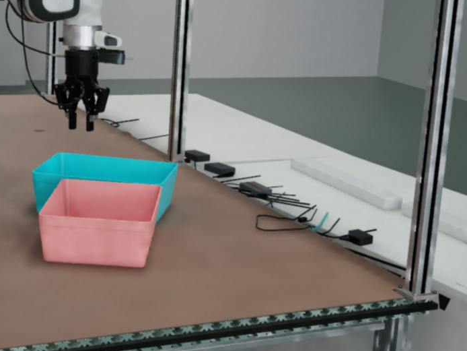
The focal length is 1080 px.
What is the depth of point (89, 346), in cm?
190.0
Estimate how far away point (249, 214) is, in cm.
275.1
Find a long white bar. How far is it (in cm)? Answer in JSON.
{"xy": [358, 185], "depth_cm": 301.8}
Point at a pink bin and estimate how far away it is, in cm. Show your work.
Location: (71, 236)
Endpoints: (39, 218), (154, 226)
Span in the image = sqrt((154 - 39)^2 + (226 - 218)^2) = 115 px
True span: about 24.1 cm
Depth = focal length * true span / span in the image = 1080 * 24.1 / 115 = 226.3 cm
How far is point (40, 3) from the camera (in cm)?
233.5
